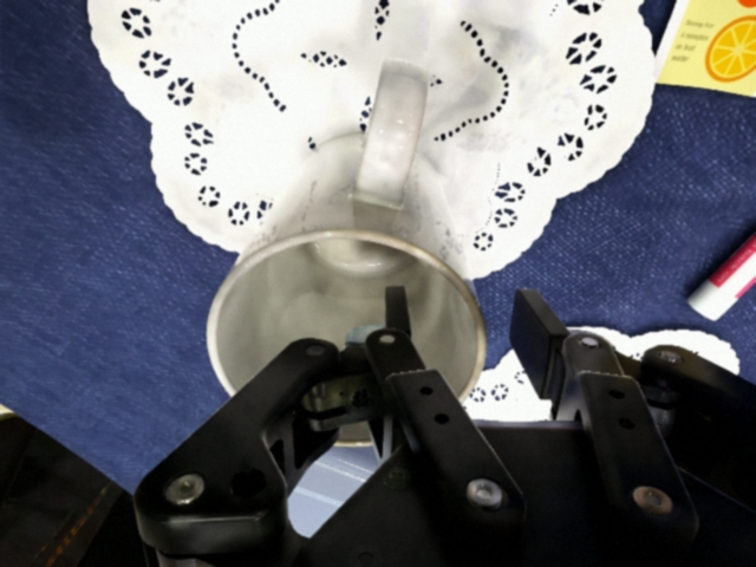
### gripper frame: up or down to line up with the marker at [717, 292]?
Down

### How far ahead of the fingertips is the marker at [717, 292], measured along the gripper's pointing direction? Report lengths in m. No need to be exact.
~0.09 metres

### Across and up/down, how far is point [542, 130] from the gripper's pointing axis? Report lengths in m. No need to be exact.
0.05 metres right, then 0.06 metres up

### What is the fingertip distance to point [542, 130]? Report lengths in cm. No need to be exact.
~11 centimetres

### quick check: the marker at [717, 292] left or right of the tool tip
Right

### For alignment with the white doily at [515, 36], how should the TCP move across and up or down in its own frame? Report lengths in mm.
31 millimetres right, then 97 millimetres up

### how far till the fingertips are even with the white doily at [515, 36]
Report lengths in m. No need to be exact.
~0.08 metres

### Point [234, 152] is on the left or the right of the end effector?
Left

